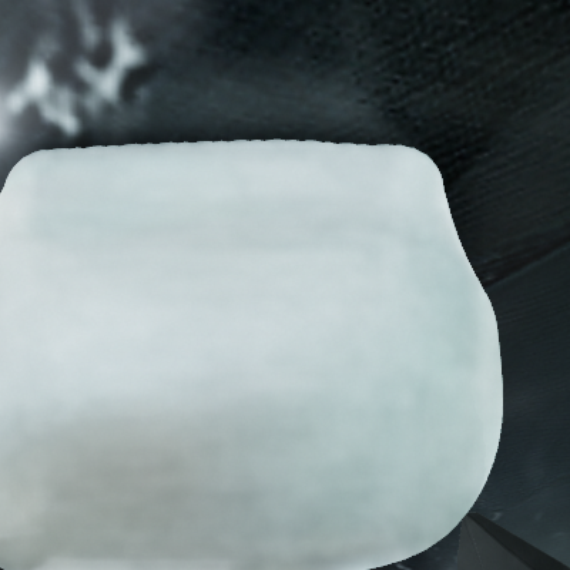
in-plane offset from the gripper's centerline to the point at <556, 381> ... Right by 9.4 centimeters / up by 1.1 centimeters.
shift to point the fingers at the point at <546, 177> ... Right by 6.8 centimeters / up by 7.3 centimeters.
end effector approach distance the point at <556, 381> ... 5.1 centimeters.
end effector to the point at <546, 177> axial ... 3.0 centimeters.
